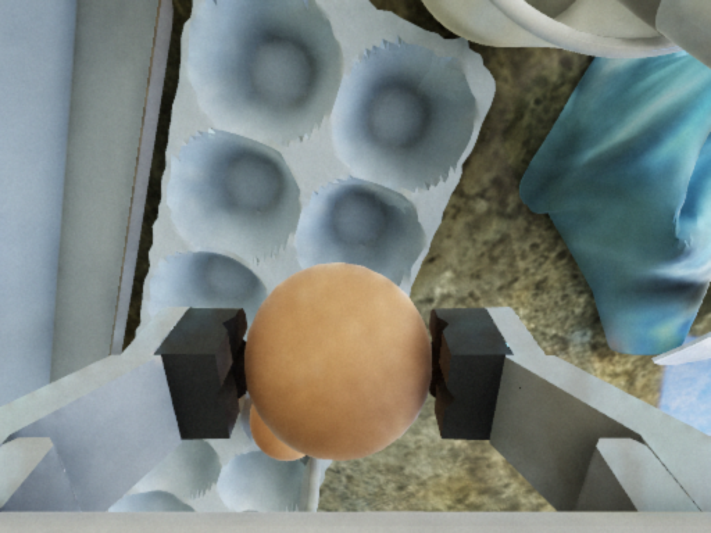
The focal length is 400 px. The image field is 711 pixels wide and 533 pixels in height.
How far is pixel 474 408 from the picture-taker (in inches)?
2.59

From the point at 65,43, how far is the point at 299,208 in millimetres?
93

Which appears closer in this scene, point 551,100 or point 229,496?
point 551,100

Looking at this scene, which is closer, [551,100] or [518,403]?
[518,403]

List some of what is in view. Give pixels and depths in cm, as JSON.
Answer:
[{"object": "egg", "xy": [342, 379], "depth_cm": 6.0}]

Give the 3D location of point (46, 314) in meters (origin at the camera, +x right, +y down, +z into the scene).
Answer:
(-0.133, 0.021, 0.173)

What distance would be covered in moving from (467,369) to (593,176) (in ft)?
0.379

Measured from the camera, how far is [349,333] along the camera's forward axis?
0.062m

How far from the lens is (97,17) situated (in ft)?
0.426

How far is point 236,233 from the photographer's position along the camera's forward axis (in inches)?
6.71

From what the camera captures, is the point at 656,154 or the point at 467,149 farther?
the point at 467,149

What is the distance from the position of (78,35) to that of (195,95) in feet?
0.142

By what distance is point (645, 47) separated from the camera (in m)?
0.080

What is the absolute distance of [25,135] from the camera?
13.7 centimetres

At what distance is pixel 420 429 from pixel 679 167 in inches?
7.30

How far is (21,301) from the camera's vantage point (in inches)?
6.40

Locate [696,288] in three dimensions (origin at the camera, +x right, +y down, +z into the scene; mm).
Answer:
(131, 8, 154)

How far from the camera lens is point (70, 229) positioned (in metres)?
0.159
